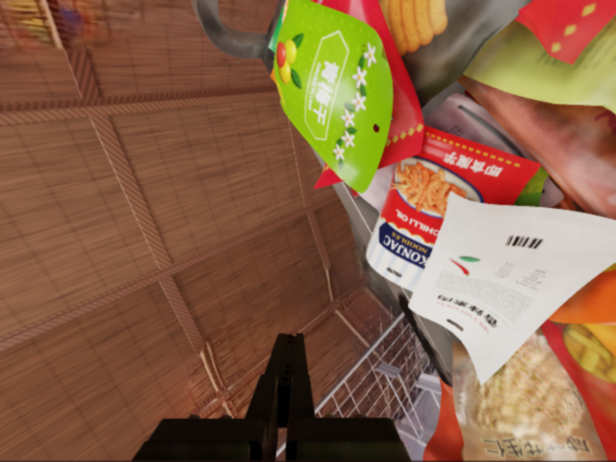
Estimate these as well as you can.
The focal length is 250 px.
- how much left or right till im lined up with the metal trolley at (x=208, y=14)
- left by 117 mm
- Left or right: which way must the jaws travel to line up with the green plum packet at (x=309, y=66)?
- right
- What's the straight-line gap from fingertip to pixel (x=510, y=454)?
- 331 mm
- Along the gripper's axis, how far is the metal trolley at (x=208, y=14) ahead of the jaws?
- 228 mm
- How far away along the pointing direction is the green plum packet at (x=309, y=66) from the gripper fingertips?
- 143 mm
